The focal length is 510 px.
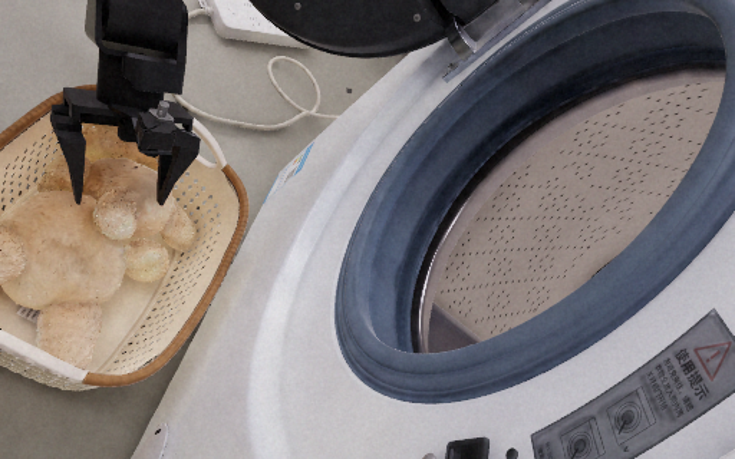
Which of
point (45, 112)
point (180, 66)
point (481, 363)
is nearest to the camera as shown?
point (481, 363)

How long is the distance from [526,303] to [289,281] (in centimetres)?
36.1

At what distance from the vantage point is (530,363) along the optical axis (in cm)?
22.4

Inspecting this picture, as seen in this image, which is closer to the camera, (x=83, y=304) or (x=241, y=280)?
(x=83, y=304)

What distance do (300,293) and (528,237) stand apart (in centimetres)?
34.5

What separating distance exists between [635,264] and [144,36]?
419 millimetres

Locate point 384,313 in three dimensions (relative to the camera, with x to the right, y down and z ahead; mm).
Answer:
(14, 72, 437)

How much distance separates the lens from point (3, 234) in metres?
0.477

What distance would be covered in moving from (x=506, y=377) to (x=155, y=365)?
0.348 meters

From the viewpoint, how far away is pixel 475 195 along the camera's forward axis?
1.718 ft

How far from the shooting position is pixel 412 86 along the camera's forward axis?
558mm

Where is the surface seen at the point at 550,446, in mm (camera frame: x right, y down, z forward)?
(69, 82, 192)

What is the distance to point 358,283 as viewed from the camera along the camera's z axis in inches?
15.94

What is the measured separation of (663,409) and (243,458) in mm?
255

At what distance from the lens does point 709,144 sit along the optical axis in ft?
0.707

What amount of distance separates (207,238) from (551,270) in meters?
0.461

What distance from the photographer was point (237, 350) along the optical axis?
0.459 meters

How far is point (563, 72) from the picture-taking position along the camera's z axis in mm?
448

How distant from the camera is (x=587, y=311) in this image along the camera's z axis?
0.703 feet

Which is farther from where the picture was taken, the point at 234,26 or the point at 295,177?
the point at 234,26

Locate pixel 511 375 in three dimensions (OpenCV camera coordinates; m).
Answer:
(0.064, 0.065, 0.227)

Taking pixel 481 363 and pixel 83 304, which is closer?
pixel 481 363

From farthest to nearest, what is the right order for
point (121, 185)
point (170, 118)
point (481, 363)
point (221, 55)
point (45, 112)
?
1. point (221, 55)
2. point (121, 185)
3. point (45, 112)
4. point (170, 118)
5. point (481, 363)
